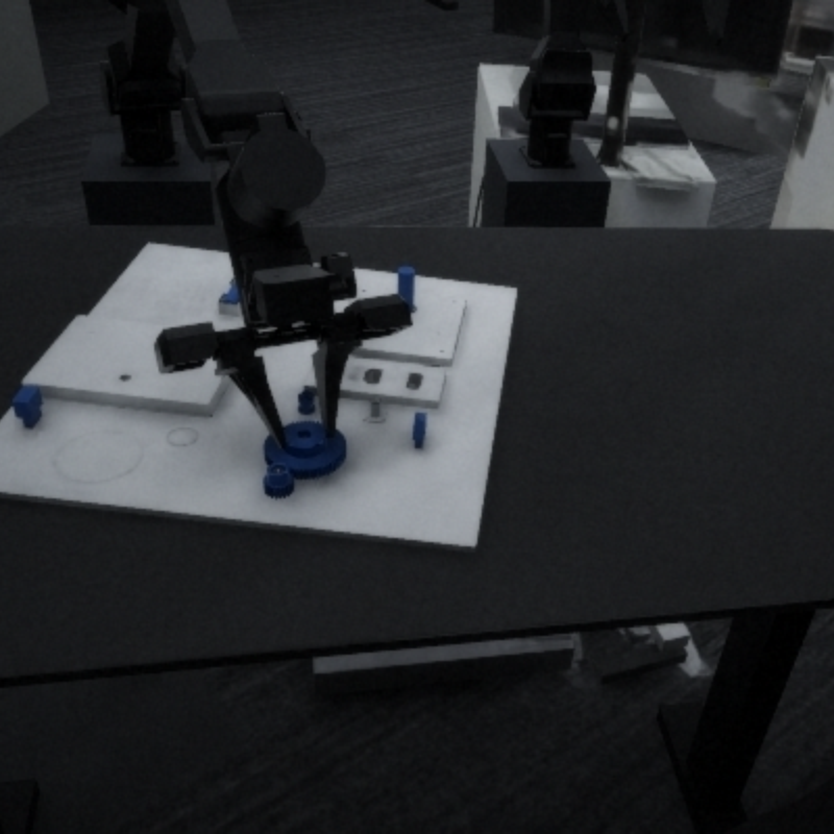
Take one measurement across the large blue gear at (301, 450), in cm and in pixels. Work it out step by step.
True size: about 6.1 cm
Opposite edges: (264, 450), (346, 450)
Size in the image = 346 - 264 = 82 px
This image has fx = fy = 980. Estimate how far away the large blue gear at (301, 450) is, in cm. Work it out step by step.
Depth = focal length * true size / size in the image = 980 * 6.1 / 82 = 72.9 cm
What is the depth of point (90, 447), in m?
0.759
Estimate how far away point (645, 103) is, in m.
2.224
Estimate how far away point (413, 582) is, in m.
0.694
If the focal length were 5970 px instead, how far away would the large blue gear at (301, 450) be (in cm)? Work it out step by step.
Depth = focal length * true size / size in the image = 5970 * 6.1 / 82 = 444.1 cm
